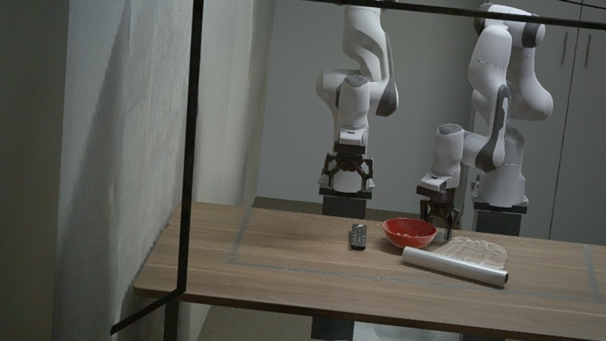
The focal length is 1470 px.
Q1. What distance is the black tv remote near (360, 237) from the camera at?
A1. Approx. 4.35 m

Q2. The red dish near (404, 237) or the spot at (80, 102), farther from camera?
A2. The red dish near (404, 237)

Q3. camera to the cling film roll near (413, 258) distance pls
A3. Approx. 4.20 m

